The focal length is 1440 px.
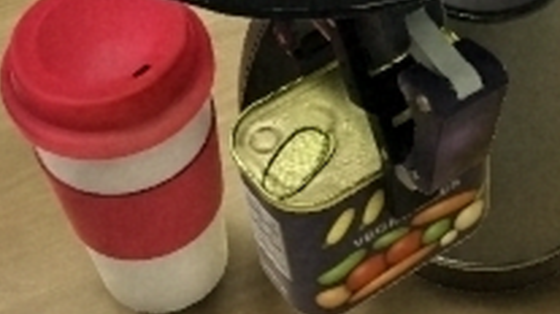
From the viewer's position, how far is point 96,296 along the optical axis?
2.540 feet

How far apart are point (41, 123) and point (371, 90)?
7.97 inches

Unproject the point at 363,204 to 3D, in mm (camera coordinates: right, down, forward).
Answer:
(31, 17, 529)

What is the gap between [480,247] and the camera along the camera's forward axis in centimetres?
71.2

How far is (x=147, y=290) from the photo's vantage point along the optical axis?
741 millimetres

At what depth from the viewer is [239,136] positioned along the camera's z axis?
539 mm

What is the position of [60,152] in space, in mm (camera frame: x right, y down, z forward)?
(-94, -2, 634)

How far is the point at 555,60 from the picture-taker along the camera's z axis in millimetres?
643

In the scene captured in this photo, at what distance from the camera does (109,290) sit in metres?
0.769

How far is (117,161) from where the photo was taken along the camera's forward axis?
0.642 metres

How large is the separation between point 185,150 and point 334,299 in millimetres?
130

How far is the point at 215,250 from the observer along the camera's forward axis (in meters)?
0.745
